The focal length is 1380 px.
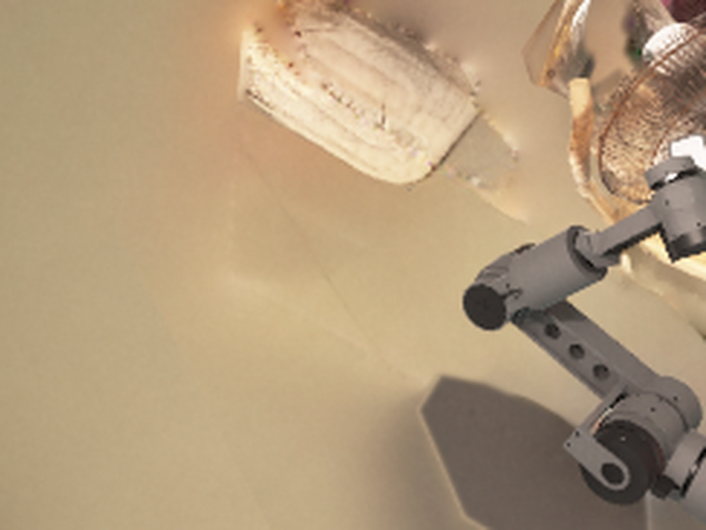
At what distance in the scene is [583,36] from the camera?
7.833 feet

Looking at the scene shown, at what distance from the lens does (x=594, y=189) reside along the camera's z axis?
2364 mm

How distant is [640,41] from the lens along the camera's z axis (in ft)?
8.211

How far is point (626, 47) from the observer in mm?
2495

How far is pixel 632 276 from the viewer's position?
2.833 meters

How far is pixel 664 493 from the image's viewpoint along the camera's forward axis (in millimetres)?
1579

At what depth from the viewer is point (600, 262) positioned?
1.587 m

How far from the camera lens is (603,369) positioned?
1722 millimetres

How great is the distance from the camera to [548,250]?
1615 mm
